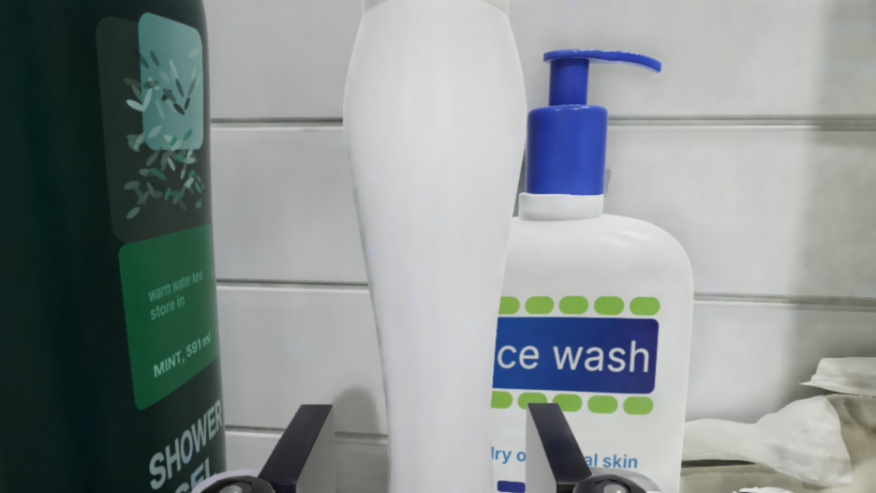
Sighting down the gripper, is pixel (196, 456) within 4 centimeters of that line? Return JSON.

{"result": false}

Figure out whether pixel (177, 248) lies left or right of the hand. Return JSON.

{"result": "left"}

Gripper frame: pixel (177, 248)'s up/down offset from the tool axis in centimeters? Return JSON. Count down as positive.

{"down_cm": -3.9}

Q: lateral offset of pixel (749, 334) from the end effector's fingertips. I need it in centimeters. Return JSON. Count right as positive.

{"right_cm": 13.6}

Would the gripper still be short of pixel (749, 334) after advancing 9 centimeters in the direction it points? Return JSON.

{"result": true}

